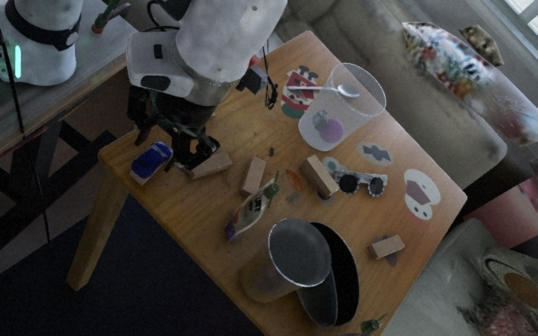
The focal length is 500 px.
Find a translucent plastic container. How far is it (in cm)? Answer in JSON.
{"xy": [363, 99], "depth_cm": 93.1}
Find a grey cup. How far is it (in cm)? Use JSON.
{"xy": [308, 261], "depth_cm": 70.0}
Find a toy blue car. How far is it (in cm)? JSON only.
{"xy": [145, 165], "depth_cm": 70.8}
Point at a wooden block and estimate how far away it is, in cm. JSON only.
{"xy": [393, 244], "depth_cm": 89.0}
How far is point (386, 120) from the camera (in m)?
1.10
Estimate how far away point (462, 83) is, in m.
1.80
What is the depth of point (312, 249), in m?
0.69
